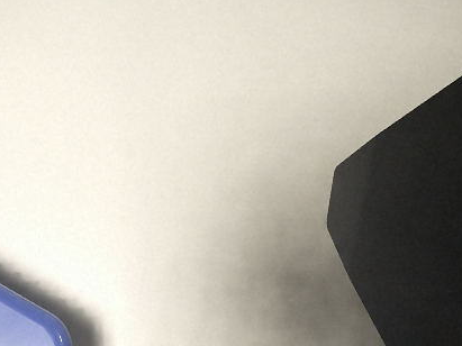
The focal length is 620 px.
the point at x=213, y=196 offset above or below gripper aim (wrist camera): 133 millimetres down
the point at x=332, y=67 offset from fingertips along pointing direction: 277 millimetres
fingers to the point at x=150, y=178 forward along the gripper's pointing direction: 223 millimetres
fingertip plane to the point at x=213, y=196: 214 millimetres
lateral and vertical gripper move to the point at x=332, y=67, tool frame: 120 millimetres right, then 78 millimetres down
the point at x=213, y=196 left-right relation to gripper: Right
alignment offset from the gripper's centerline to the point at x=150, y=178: 6 millimetres right, then 126 millimetres down
